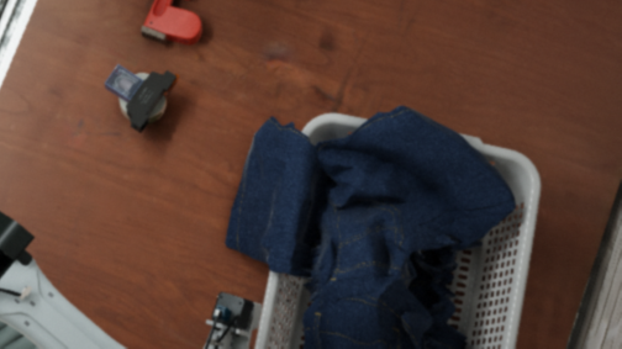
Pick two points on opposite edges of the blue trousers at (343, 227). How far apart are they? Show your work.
Physical span: about 29.4 cm
Endpoints: (228, 227), (492, 227)
Span in the image = 492 - 228 = 264 px
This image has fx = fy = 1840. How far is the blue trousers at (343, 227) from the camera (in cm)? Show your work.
Distance from the camera = focal length * physical span / span in the image = 1840 * 29.4 / 264 = 204.9 cm
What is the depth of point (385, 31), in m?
2.138
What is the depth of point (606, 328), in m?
1.955
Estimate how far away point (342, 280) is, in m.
1.914
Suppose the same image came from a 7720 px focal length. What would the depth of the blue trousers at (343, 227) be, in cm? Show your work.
Distance from the camera = focal length * physical span / span in the image = 7720 * 29.4 / 264 = 859.7 cm
